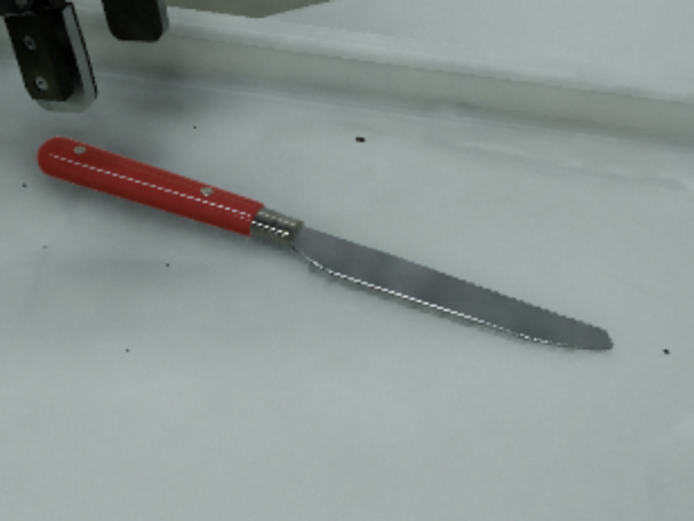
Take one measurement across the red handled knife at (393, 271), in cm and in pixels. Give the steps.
Actual size: about 20.9 cm
Edge pixels: (38, 148), (612, 347)
Size in pixels = sqrt((612 - 38)^2 + (347 - 148)^2) = 608 px
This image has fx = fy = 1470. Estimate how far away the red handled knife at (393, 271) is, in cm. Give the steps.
Depth = focal length * actual size / size in pixels = 1470 * 20.9 / 608 = 50.5 cm
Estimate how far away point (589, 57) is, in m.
0.623
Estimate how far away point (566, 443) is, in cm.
43.7
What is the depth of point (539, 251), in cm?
50.9
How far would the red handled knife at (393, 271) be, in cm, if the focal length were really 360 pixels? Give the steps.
Depth = focal length * actual size / size in pixels = 360 * 20.9 / 608 = 12.4 cm
